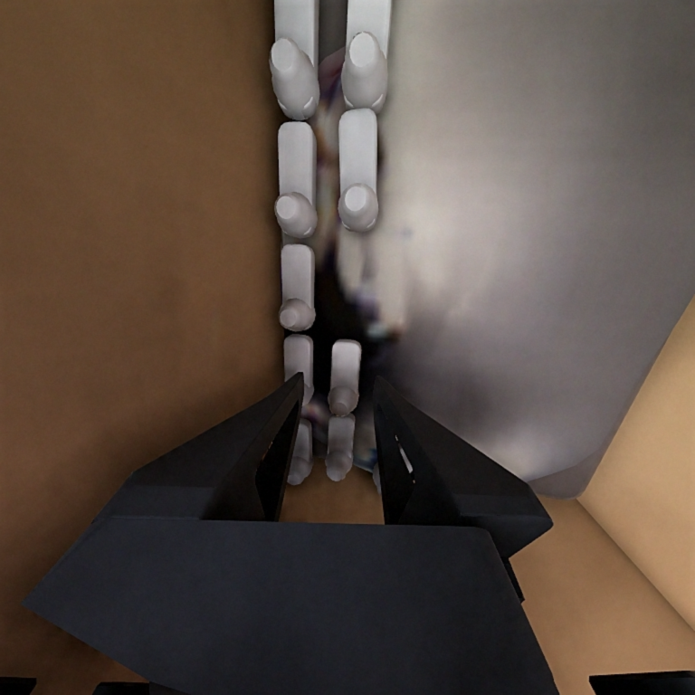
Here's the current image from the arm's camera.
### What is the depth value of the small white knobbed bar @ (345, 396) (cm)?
The small white knobbed bar @ (345, 396) lies at roughly 12.4 centimeters from the camera.

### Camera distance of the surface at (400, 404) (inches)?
From the viewpoint of this photo, the surface at (400, 404) is 3.2 inches away.

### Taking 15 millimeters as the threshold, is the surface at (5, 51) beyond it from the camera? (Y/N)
Y

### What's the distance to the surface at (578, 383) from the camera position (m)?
The camera sees the surface at (578, 383) at a depth of 0.118 meters.

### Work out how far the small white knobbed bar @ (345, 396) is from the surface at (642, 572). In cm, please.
The distance of the small white knobbed bar @ (345, 396) from the surface at (642, 572) is about 18.8 centimeters.

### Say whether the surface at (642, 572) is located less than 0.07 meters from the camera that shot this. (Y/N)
N

